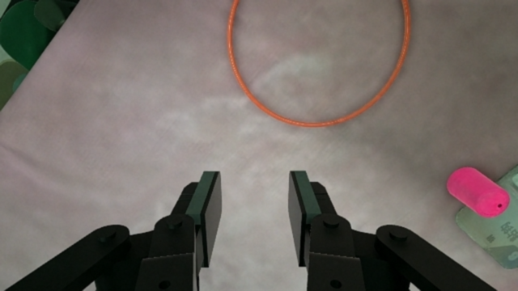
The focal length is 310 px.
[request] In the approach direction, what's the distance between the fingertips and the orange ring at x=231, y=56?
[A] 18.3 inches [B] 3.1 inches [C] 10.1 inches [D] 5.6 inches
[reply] [D] 5.6 inches
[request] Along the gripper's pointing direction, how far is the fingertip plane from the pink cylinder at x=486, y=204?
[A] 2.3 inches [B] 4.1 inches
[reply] [B] 4.1 inches
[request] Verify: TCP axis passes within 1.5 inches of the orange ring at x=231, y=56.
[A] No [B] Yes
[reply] [A] No
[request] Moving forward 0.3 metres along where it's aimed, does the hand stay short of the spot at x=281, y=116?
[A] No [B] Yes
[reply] [A] No
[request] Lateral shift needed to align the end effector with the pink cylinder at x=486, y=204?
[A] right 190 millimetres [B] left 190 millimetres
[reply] [A] right 190 millimetres
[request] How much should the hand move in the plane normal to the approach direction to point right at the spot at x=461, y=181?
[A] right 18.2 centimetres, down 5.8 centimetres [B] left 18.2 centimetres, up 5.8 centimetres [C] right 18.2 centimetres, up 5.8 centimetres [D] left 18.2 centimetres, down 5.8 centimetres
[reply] [A] right 18.2 centimetres, down 5.8 centimetres
